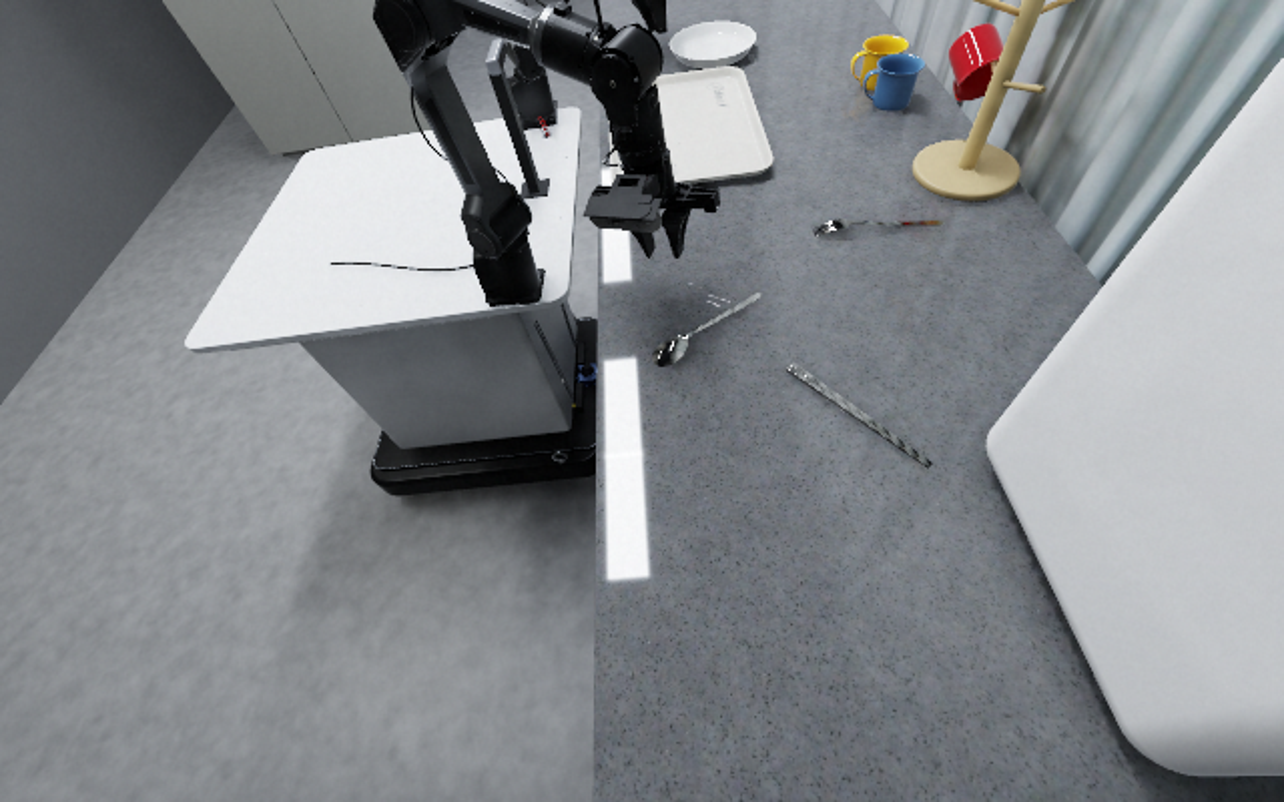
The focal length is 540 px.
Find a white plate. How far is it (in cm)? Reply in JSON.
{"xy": [707, 53], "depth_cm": 116.9}
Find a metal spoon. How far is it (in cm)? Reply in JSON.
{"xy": [665, 351], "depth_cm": 68.8}
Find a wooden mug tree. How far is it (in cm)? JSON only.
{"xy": [937, 163], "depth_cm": 84.5}
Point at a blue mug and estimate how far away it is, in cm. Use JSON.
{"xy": [895, 91], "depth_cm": 93.6}
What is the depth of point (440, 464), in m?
1.514
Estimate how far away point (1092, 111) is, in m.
0.704
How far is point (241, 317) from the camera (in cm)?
100.4
